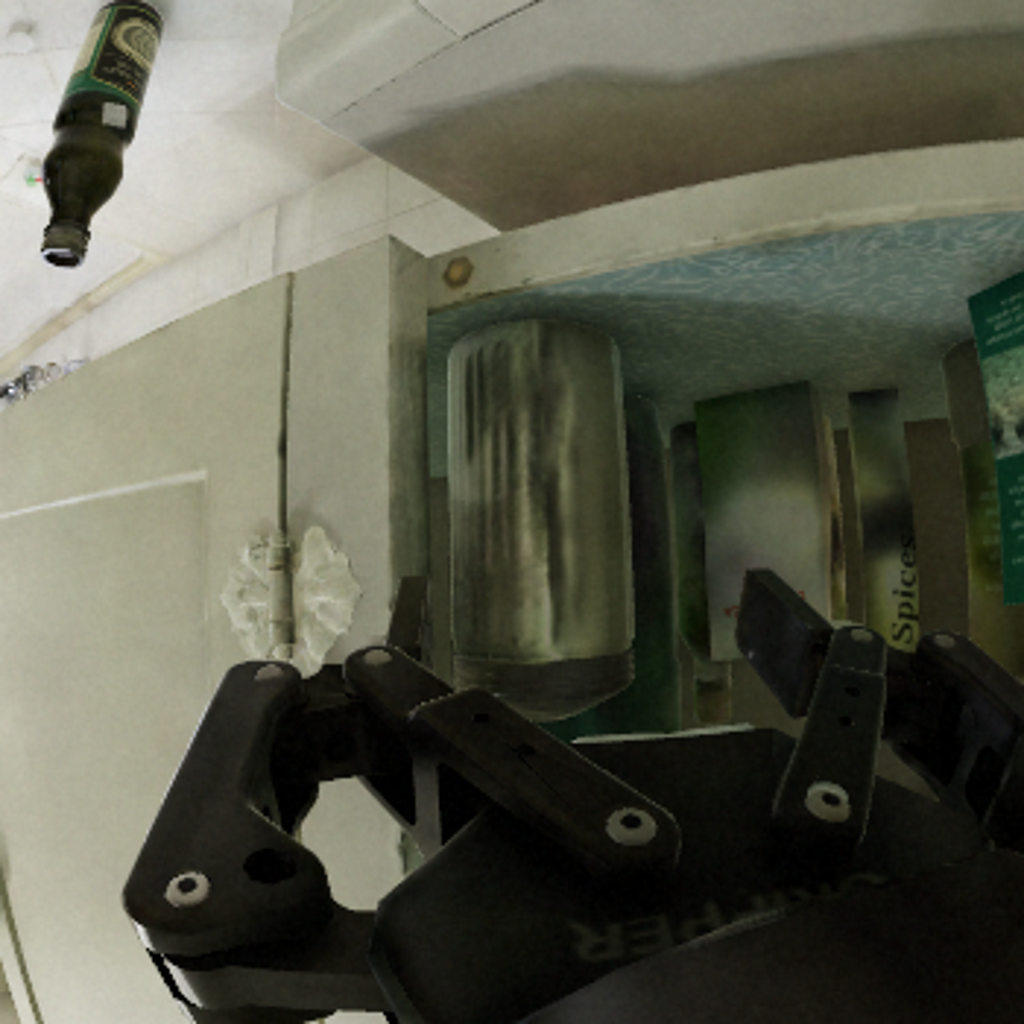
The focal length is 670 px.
Am I right that the silver shaker bottle seen at column 548, row 384 is wider than 100mm? (yes/no)
No.
How far away from the viewer does the silver shaker bottle seen at column 548, row 384 sit? (in millimeters) Digits only.
227
What does the silver shaker bottle seen at column 548, row 384 measure lengthwise? (in millimeters) Digits only.
118
